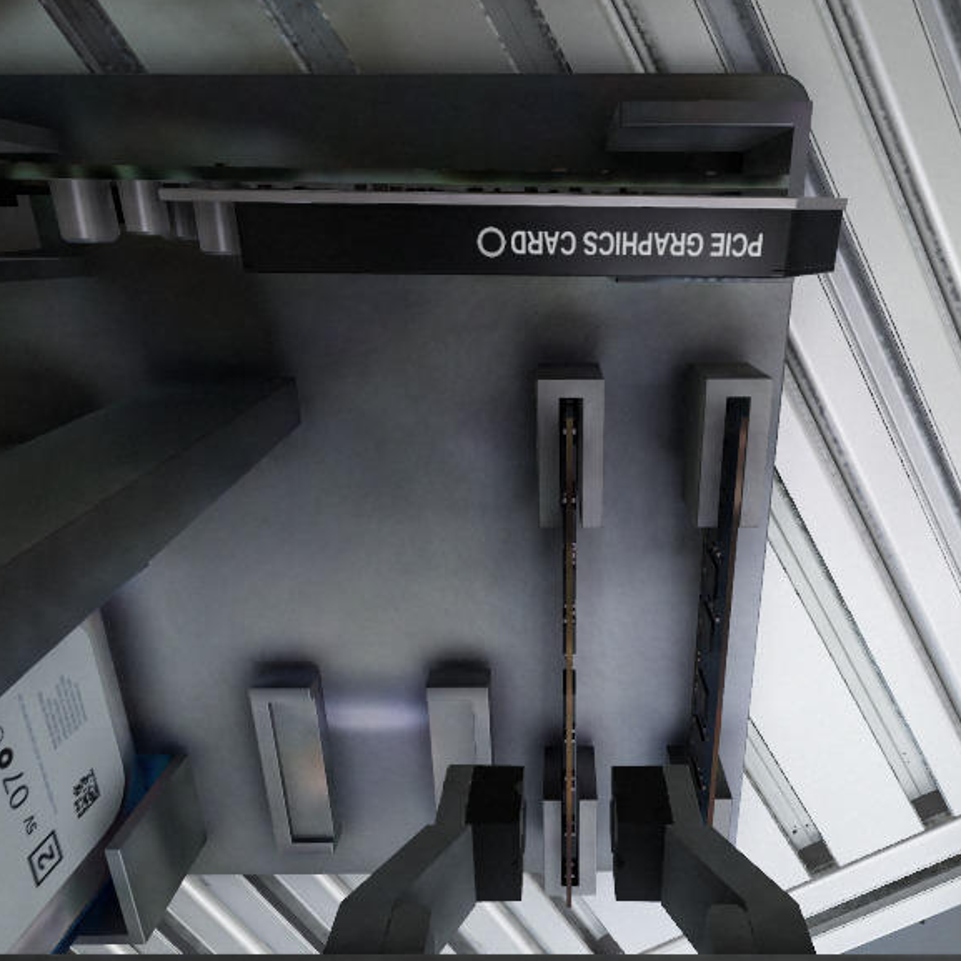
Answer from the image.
How far apart sideways are the gripper tips and the surface at x=39, y=680, and in what direction?
[1] 4.8 inches left
[2] 4.8 inches right
1
would 1.7 inches of forward travel leave the gripper short of the surface at x=39, y=680
[1] Yes
[2] No
2
Looking at the gripper, is the surface at x=160, y=768 off to its left or its right?
[1] left
[2] right
1
By how much, and which way, is the surface at x=597, y=298 off to the side of the gripper in inches?
0.3 inches right.
Would you say the ram at x=568, y=755 is less than 2 inches from the gripper's fingertips?
[1] No
[2] Yes
2
